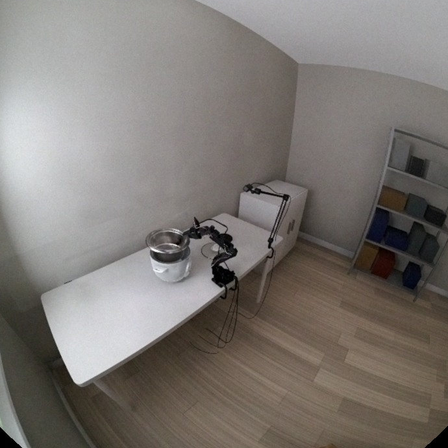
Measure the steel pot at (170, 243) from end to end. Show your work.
Actual span ≈ 20.4 cm
Edges: (146, 245), (188, 245)
Span in the image = 188 - 146 = 42 px
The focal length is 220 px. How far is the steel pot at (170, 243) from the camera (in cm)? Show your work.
Distance = focal length * actual span / span in the image = 220 * 20.4 / 42 = 106.9 cm
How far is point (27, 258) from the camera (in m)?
0.773
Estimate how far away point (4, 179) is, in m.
0.605
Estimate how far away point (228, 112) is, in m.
1.627
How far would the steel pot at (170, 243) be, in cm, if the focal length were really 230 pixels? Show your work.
Distance = focal length * actual span / span in the image = 230 * 20.4 / 42 = 111.7 cm
